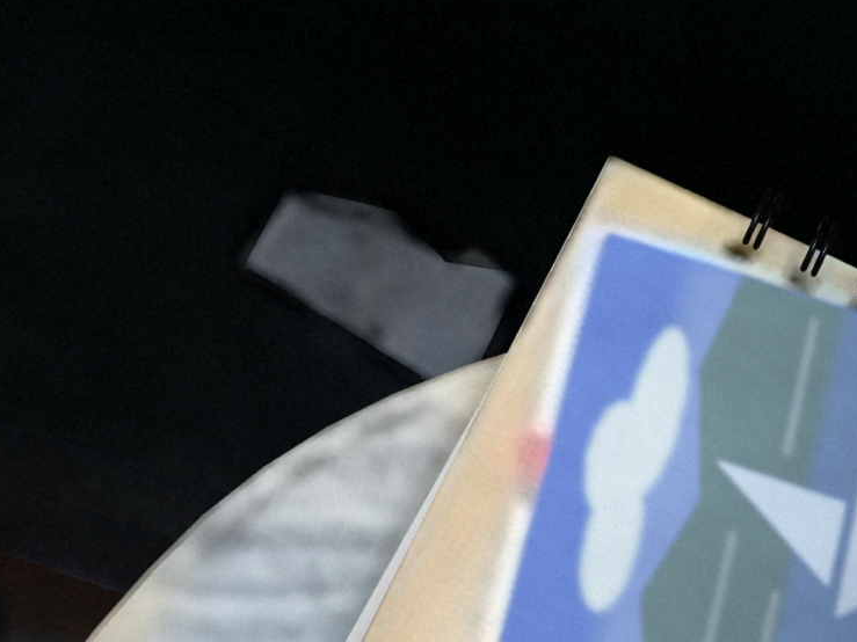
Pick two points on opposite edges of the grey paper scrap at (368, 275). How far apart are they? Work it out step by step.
Actual size ~ 8.2 cm
Endpoints: (265, 225), (492, 336)
Size in the image = sqrt((492 - 265)**2 + (336 - 225)**2) = 253 px
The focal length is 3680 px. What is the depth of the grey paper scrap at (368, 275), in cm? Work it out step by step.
Distance = focal length * actual size / size in the image = 3680 * 8.2 / 253 = 119.3 cm
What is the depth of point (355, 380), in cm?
116.8
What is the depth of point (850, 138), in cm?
126.2
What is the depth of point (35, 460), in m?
1.113
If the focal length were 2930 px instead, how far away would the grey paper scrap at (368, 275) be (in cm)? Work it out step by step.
Distance = focal length * actual size / size in the image = 2930 * 8.2 / 253 = 95.0 cm
